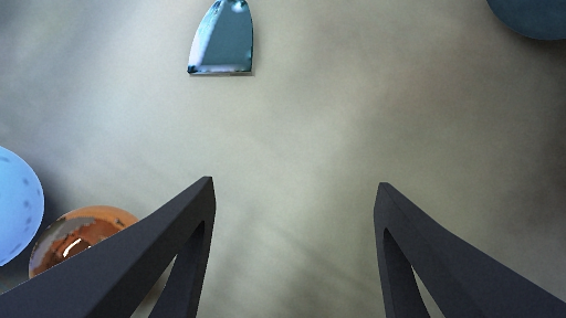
Prompt: Camera-wise, the point at (85,243) or the point at (420,247), which is closer?
1. the point at (420,247) 2. the point at (85,243)
Response: 1. the point at (420,247)

Prompt: closer one? the point at (220,51) / the point at (203,209)
1. the point at (220,51) 2. the point at (203,209)
Response: 2. the point at (203,209)

Prompt: Distance, the point at (420,247) to the point at (220,51)?
1. 0.15 m 2. 0.37 m 3. 0.23 m 4. 0.60 m
Response: 1. 0.15 m

Prompt: Depth ordering question: the point at (416,255) in front of the point at (203,23) relative to the camera?
1. Yes 2. No
Response: 1. Yes

Prompt: What distance separates the point at (201,266) from the camera?
1. 0.16 m 2. 0.11 m
Response: 2. 0.11 m

